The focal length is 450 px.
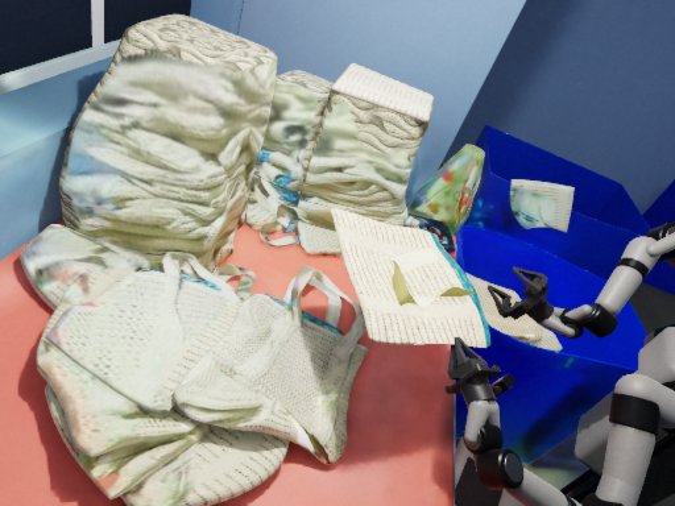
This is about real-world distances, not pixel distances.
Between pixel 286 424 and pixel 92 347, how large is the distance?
16.46 inches

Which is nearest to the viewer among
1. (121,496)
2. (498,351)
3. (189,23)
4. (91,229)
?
(121,496)

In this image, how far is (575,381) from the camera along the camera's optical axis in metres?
1.58

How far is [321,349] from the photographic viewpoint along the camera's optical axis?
1159 mm

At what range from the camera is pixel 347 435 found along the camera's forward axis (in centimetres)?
101.5

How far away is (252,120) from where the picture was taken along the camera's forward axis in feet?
4.25

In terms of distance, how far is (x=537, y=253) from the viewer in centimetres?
200.3

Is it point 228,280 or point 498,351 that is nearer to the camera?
point 228,280

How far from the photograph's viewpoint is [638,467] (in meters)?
0.88

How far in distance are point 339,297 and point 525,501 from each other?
2.344 feet

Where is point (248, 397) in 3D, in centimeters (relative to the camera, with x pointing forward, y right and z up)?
(88.0, -17.6, -28.5)

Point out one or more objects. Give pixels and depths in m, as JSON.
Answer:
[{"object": "heaped bag", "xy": [169, 36], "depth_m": 1.128}, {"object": "cream knitted bag", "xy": [422, 305], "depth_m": 0.949}]

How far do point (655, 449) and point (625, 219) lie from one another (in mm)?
1412

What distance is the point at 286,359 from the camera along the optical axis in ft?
3.50

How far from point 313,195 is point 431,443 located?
836mm

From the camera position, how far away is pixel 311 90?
139.7 cm

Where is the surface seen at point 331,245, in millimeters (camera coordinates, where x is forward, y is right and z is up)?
(1492, -20, 24)

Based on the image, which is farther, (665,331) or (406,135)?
(406,135)
